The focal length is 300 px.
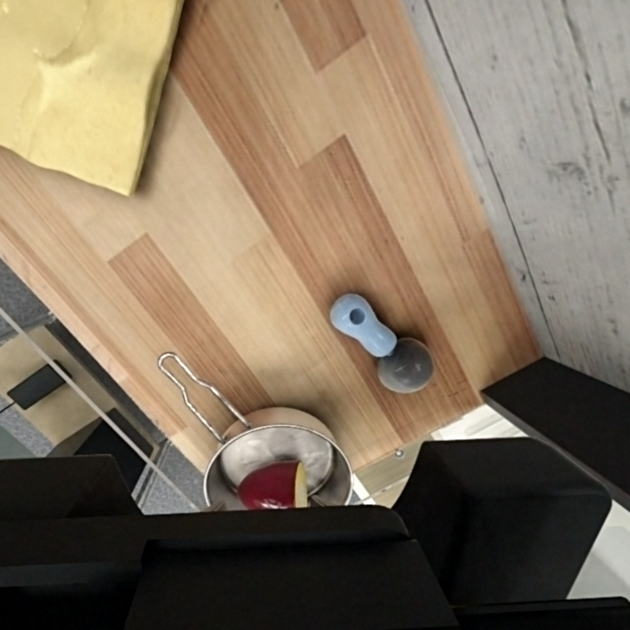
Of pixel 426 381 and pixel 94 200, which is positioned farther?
pixel 426 381

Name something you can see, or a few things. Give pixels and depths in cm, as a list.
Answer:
- scoop (352,312): 19.5 cm

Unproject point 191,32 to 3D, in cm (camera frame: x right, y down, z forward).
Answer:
(-6.3, -13.6, 14.8)

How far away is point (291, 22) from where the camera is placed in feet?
0.515

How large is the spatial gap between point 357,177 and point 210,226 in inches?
3.43

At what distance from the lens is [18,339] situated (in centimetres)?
61.0

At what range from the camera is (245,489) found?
194 millimetres

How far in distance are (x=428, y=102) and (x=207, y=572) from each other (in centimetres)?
21.4

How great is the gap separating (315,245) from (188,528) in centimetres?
16.8

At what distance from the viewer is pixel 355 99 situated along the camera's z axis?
171 millimetres

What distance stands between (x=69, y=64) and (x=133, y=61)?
0.094ft

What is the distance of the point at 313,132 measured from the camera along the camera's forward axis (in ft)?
0.560

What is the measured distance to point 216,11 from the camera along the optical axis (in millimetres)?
149

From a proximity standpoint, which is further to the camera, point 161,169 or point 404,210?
point 404,210

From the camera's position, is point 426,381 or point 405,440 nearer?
point 426,381

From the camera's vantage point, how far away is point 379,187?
0.185 meters

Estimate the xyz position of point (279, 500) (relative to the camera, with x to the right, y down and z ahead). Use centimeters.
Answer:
(-2.5, 12.0, 18.5)

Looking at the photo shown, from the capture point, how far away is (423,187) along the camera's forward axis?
190mm
